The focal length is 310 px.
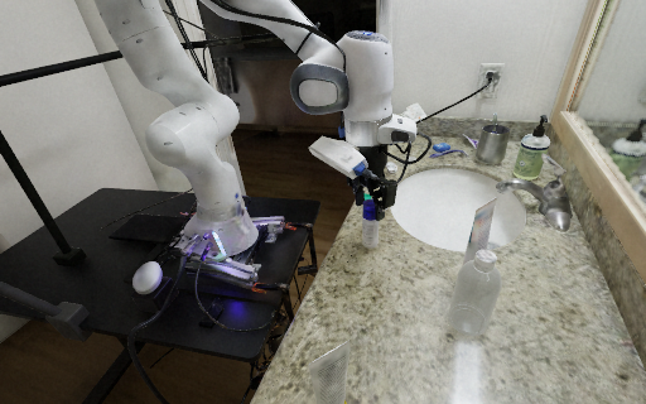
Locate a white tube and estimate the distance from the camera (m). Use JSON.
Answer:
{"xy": [324, 381], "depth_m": 0.383}

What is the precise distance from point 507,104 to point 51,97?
2018 mm

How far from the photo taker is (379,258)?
2.294ft

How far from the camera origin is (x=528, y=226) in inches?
29.23

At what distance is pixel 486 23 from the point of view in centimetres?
98.4

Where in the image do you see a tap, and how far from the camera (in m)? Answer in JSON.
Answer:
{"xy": [559, 217], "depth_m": 0.732}

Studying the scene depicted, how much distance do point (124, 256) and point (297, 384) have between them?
75.6cm

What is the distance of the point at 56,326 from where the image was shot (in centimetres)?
75.9

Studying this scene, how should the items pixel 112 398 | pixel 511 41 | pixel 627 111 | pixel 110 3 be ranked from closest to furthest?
pixel 110 3
pixel 627 111
pixel 511 41
pixel 112 398

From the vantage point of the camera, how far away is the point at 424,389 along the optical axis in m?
0.465

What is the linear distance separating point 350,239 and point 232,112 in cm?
41.8

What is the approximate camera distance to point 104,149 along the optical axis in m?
1.756

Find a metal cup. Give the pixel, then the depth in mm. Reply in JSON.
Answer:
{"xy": [487, 144], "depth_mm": 960}

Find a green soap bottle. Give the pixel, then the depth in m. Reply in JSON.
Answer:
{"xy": [530, 162], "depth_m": 0.869}

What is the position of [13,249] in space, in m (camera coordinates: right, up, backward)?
(-1.051, -0.160, -1.042)

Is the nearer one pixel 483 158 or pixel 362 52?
pixel 362 52

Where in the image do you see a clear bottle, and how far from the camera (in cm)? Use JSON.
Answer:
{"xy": [476, 285], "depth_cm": 46.6}

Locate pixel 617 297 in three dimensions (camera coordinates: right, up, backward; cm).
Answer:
(52.9, -17.1, -55.1)

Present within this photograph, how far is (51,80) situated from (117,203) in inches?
31.69

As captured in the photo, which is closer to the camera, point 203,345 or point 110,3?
point 110,3

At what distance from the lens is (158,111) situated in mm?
1726

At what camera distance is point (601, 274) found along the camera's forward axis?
23.98 inches
